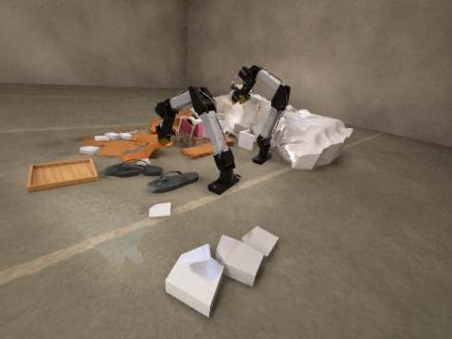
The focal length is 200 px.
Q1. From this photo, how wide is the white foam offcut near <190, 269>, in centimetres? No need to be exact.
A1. 13

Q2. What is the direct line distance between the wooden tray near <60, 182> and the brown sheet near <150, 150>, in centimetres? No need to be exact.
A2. 43

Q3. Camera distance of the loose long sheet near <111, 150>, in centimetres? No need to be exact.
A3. 114

